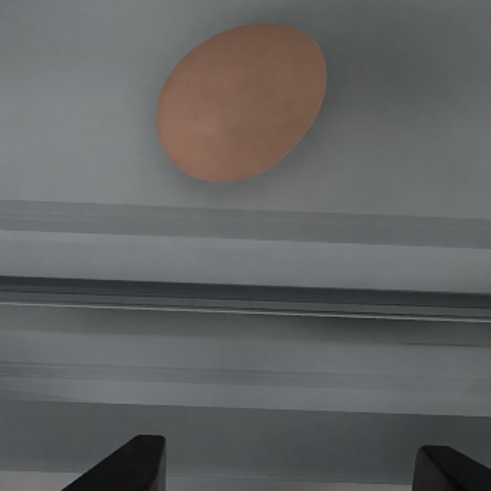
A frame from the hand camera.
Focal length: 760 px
Q: Within 3 cm, is the end effector aimed at the brown egg?
[a] No [b] Yes
A: a
Q: Within 2.2 cm, is the end effector aimed at the spot at (207, 83)?
[a] No [b] Yes
A: a
Q: Within 2.2 cm, is the end effector aimed at the spot at (252, 85)?
[a] Yes [b] No
A: b
Q: How far past the fingertips, in the pointing direction, is the brown egg?
[a] 7 cm [b] 12 cm
A: b
Q: How far to go forward till I'm level with the spot at (207, 83)?
[a] 7 cm [b] 13 cm
A: b
